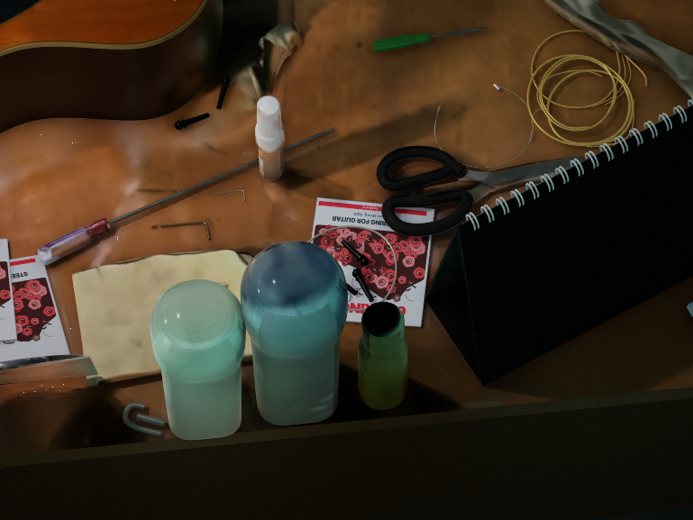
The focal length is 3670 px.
I need the actual distance from the desk calendar near (649, 234) to the black scissors near (442, 196), not the on-screen one. Use meters.
approximately 0.18 m
distance camera the string package near (56, 362)
Use meters.
approximately 2.65 m
Along the viewing direction, how far away is the large translucent bottle near (304, 335)? Use meters.
approximately 2.64 m
camera to the gray cloth rag near (588, 16) distance pls
Use meters.
approximately 2.94 m
distance camera the point at (619, 278)
Use meters.
approximately 2.80 m
Tell me the distance from the camera to the small bottle near (387, 387). Use meters.
approximately 2.76 m
the depth at the point at (409, 146)? Use meters.
approximately 2.90 m
Checking: how far is the desk calendar near (649, 234) from my camera right now? Use meters.
approximately 2.79 m
